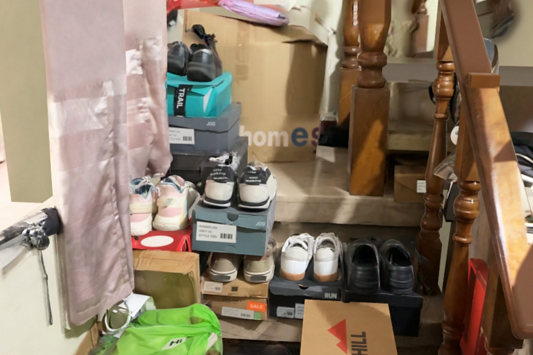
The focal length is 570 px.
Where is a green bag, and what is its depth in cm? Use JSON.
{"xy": [186, 342], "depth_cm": 121.8}
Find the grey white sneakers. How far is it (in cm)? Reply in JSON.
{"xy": [218, 182], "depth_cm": 143.4}
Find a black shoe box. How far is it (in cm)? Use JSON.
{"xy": [392, 298], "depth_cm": 142.1}
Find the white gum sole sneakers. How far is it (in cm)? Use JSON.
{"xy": [303, 251], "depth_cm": 152.7}
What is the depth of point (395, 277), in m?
1.422
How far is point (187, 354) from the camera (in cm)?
119.8
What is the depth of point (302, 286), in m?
1.486
